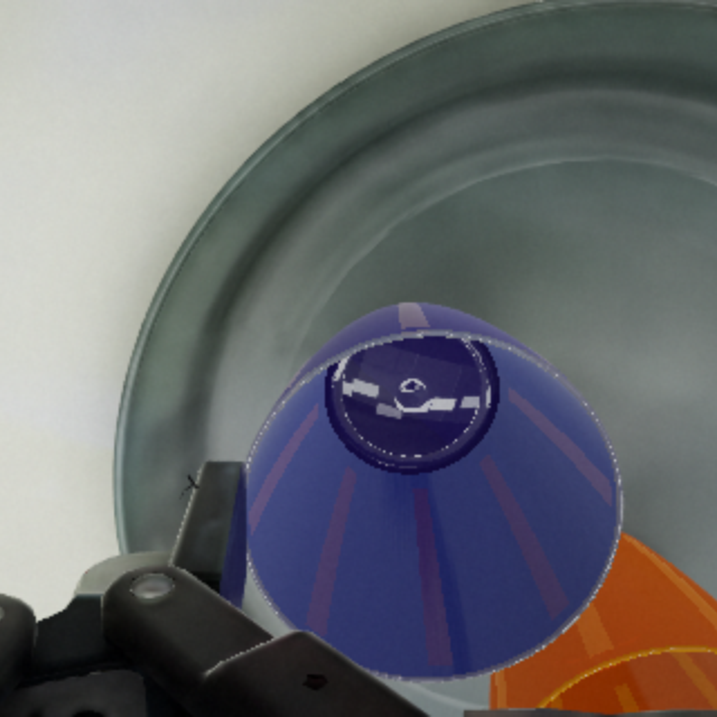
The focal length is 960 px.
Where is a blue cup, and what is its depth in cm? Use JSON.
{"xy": [399, 473], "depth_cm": 27.2}
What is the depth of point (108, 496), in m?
0.28
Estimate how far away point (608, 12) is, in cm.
21.7
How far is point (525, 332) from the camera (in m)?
0.26
